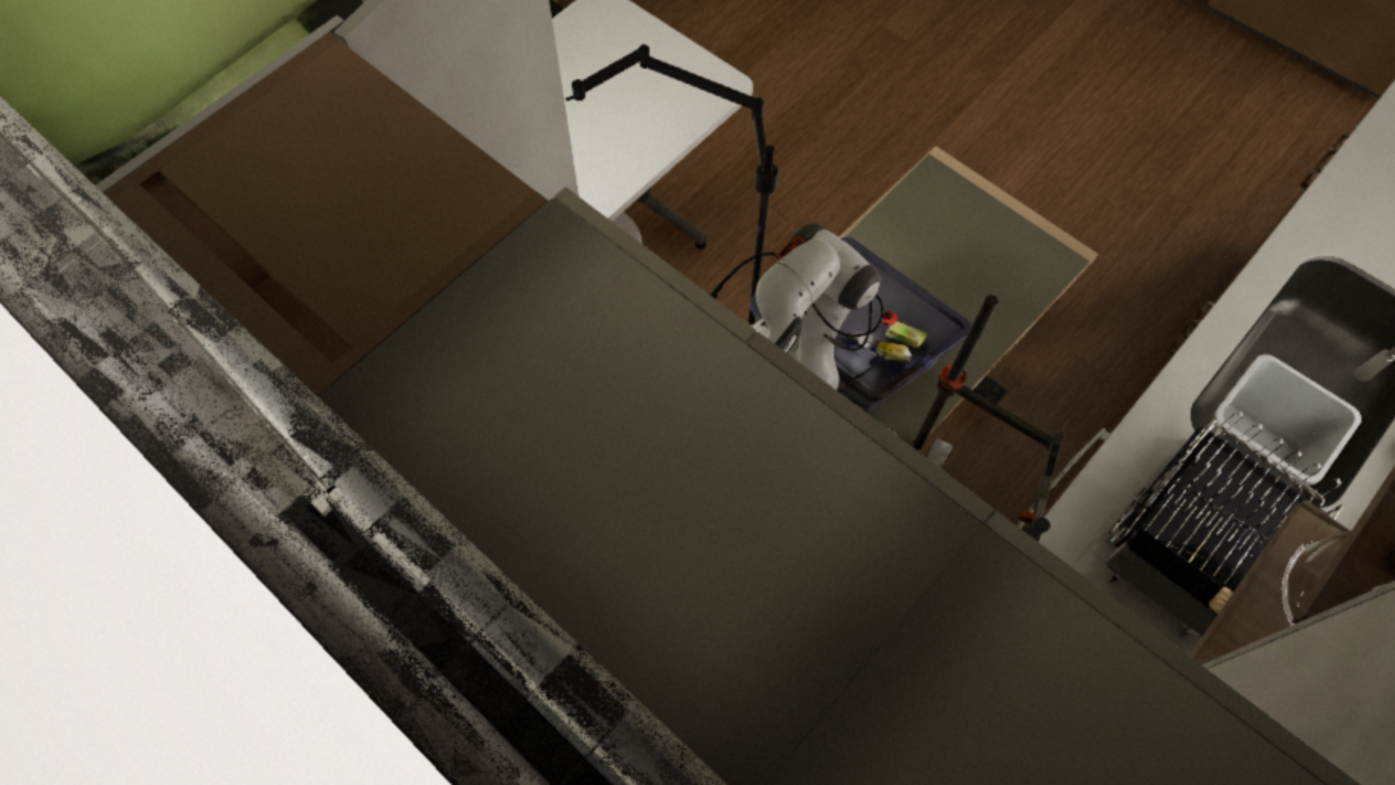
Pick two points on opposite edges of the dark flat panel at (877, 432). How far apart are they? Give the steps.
True span ≈ 29.5 cm
Edges: (752, 337), (987, 516)
Span in the image = √((987 − 752)² + (516 − 337)²) = 295 px
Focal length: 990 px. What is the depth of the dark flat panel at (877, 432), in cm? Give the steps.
Depth = focal length × true span / span in the image = 990 × 29.5 / 295 = 99.0 cm
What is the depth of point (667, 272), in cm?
107.3
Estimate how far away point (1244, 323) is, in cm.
263.8
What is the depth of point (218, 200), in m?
1.131
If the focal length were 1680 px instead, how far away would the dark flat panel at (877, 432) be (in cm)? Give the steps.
Depth = focal length × true span / span in the image = 1680 × 29.5 / 295 = 168.0 cm
